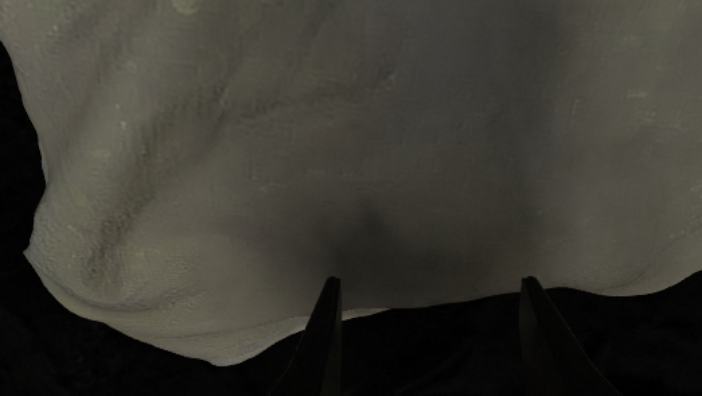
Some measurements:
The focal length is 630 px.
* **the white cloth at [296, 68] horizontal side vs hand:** left
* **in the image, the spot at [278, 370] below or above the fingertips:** below
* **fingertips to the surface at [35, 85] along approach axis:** 48mm
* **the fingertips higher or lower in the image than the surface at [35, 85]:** lower
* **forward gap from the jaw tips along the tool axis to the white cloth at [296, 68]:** 33mm
